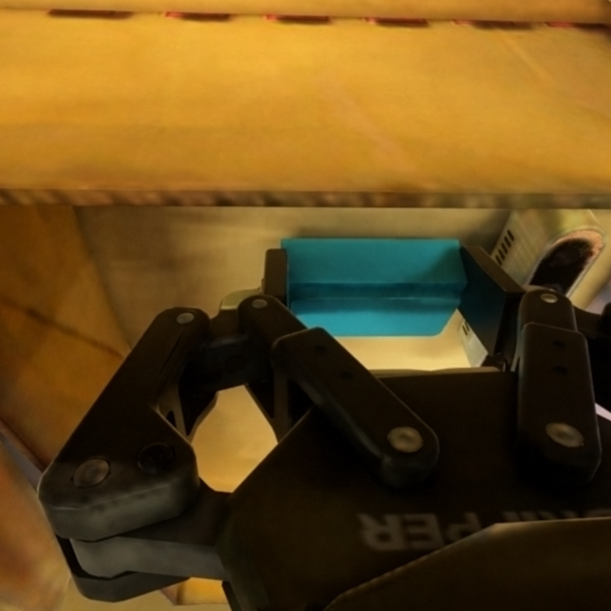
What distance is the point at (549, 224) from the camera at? 147 mm.
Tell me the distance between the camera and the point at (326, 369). Looks like 88 mm.
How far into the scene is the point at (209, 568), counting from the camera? It's 73 mm away.
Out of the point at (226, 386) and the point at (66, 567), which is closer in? The point at (226, 386) is nearer.
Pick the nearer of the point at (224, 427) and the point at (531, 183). Closer: the point at (531, 183)
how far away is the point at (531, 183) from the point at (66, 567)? Around 319 mm, point to point.
